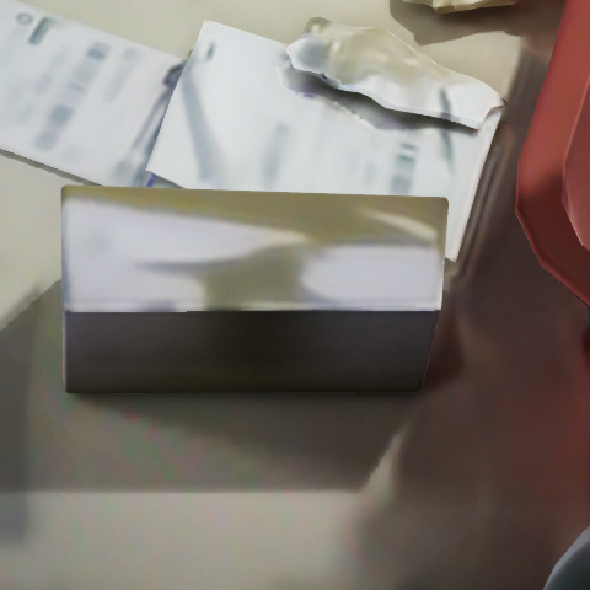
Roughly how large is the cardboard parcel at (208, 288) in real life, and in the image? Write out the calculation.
Physical size ≈ 13.7 cm
Endpoints: (61, 288), (442, 288)
Size in the image = 442 - 61 = 381 px
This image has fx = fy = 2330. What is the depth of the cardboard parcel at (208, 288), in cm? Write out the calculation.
Depth = focal length × physical size / size in the image = 2330 × 13.7 / 381 = 83.8 cm
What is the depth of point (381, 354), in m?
0.86
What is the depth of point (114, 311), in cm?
83.2
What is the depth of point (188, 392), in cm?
88.0
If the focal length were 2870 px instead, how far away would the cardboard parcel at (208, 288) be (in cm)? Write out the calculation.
Depth = focal length × physical size / size in the image = 2870 × 13.7 / 381 = 103.2 cm
